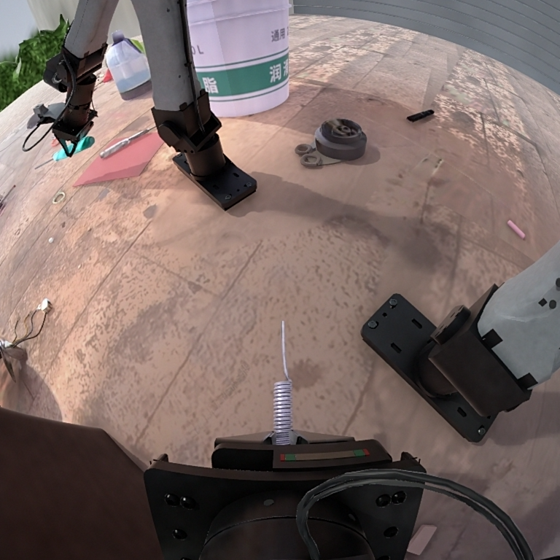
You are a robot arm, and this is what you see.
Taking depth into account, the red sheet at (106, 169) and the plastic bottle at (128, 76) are 50 cm apart.
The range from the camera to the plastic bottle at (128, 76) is 70 cm.
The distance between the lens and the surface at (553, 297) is 9 cm.
